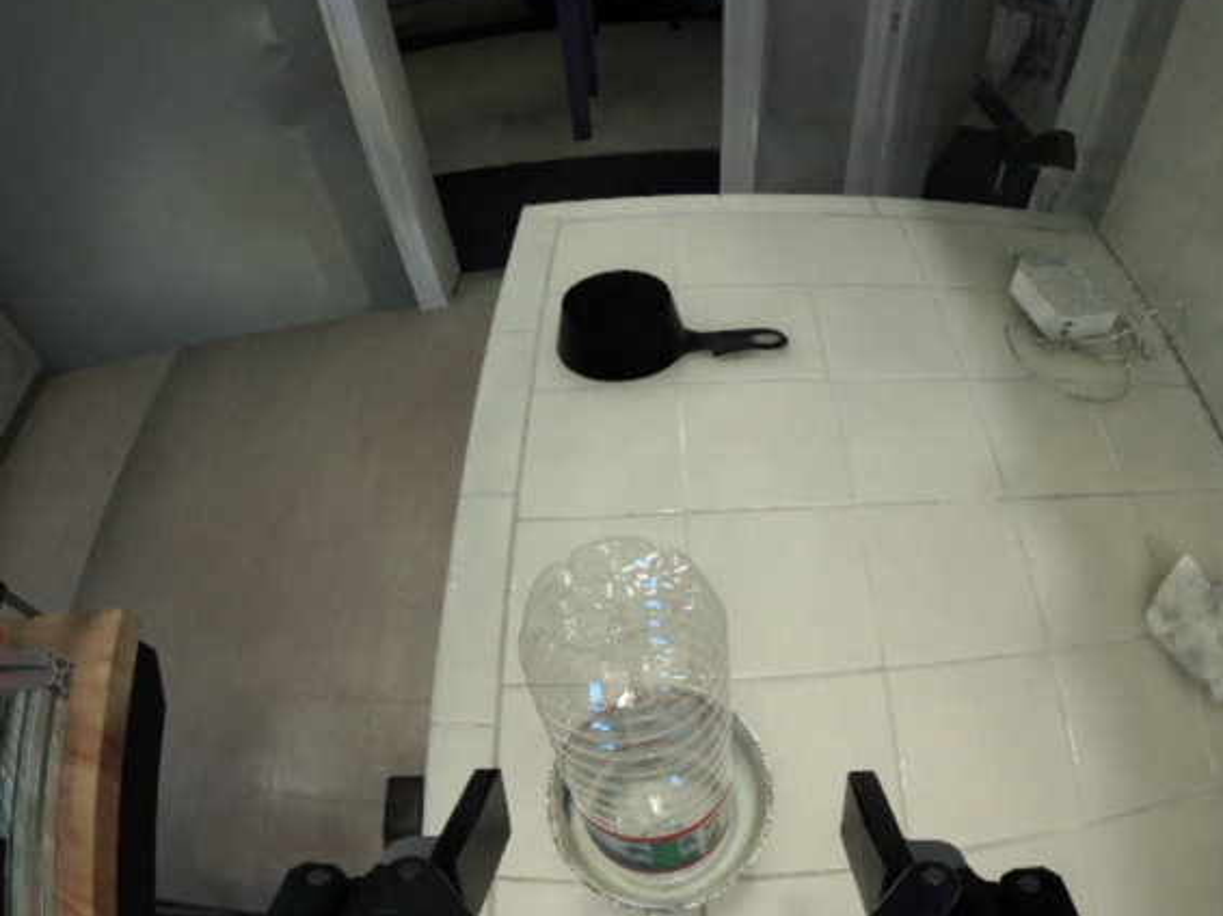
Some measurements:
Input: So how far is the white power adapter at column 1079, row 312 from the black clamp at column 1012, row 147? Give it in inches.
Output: 10.2 inches
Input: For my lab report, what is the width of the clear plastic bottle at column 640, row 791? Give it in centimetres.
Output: 5.8 centimetres
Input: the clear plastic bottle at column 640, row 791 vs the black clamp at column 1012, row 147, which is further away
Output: the black clamp
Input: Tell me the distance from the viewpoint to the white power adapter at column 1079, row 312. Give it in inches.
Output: 18.9 inches
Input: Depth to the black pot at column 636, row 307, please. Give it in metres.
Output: 0.459 metres
